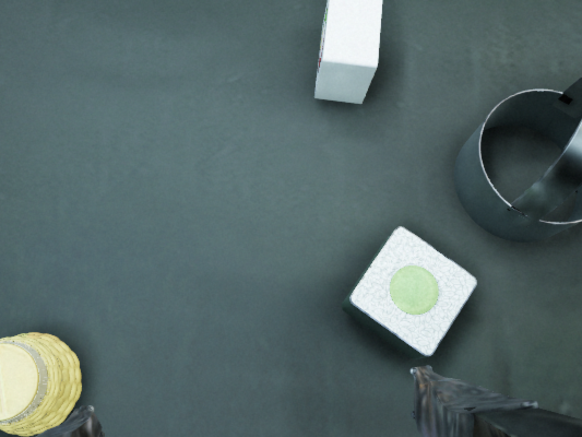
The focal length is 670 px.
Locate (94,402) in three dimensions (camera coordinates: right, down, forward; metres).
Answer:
(-0.077, 0.072, 0.257)

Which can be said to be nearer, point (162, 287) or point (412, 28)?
point (162, 287)

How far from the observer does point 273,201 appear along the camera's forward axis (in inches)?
11.15

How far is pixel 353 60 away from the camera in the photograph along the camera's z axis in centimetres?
26.1

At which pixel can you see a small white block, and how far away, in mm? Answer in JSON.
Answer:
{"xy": [352, 49], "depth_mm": 262}

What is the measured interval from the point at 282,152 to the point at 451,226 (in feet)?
0.259

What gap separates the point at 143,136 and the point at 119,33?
5.1cm

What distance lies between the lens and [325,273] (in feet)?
0.908

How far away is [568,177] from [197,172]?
146 millimetres

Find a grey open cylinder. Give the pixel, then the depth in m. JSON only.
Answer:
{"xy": [563, 122], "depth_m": 0.283}

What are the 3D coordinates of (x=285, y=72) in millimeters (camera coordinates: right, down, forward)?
(-2, -65, 299)

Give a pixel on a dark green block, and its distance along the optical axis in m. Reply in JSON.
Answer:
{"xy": [424, 284], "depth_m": 0.255}

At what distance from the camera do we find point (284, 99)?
29.5 cm

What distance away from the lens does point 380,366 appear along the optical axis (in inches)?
10.57

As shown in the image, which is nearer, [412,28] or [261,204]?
[261,204]

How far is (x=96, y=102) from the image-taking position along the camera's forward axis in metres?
0.289

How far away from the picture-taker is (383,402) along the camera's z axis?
26.5cm

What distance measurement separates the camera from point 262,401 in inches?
10.31

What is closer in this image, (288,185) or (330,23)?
(330,23)

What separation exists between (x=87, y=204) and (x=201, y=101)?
67 mm
